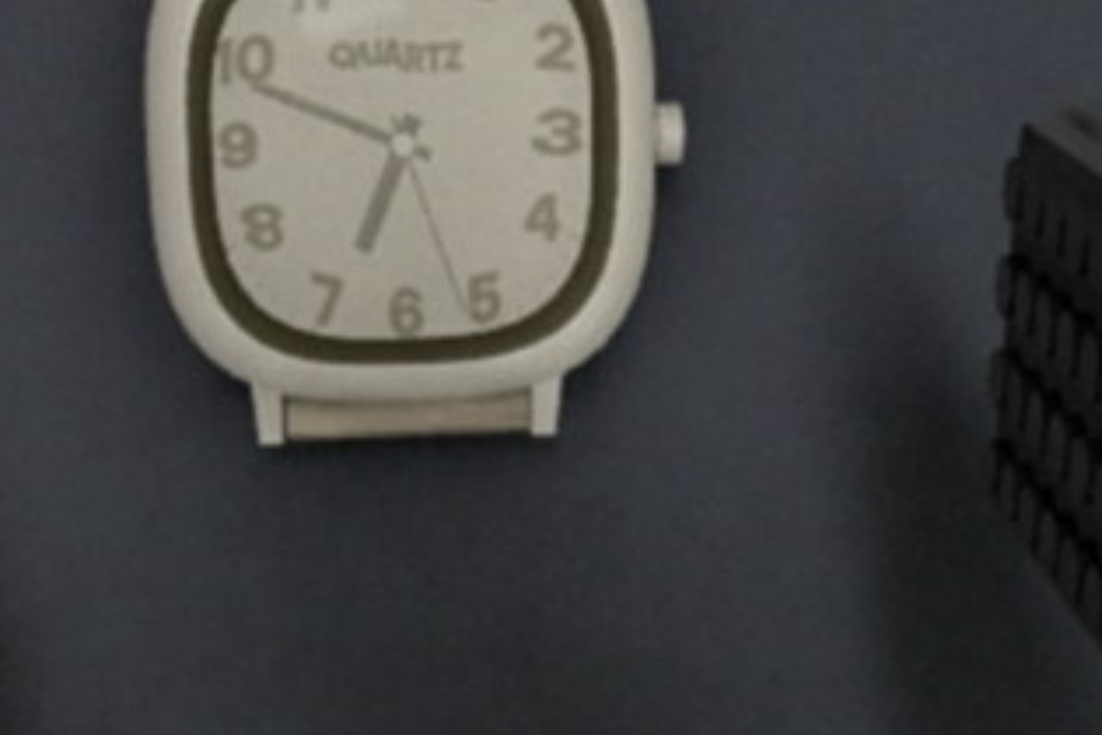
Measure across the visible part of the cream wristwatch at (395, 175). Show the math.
Actual size ≈ 3.4 cm
Endpoints: (146, 175), (654, 175)
Apparent size = 654 - 146 = 508 px
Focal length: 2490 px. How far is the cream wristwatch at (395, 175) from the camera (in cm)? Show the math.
Depth = focal length * actual size / apparent size = 2490 * 3.4 / 508 = 16.7 cm
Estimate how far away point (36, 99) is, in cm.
18.2
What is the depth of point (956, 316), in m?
0.183
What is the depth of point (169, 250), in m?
0.168
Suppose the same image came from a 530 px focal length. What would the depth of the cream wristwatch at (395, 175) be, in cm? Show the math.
Depth = focal length * actual size / apparent size = 530 * 3.4 / 508 = 3.5 cm
